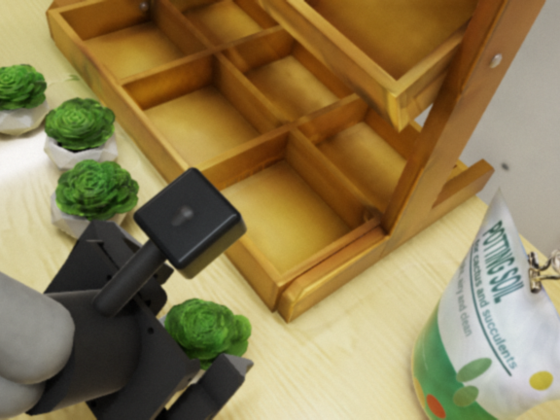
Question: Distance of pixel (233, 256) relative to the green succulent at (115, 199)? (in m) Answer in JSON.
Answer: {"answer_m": 0.111}

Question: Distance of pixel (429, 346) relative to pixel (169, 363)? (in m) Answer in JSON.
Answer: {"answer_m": 0.208}

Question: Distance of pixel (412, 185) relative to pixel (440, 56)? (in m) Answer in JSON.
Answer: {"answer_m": 0.119}

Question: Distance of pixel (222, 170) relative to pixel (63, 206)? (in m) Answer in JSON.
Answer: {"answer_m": 0.140}

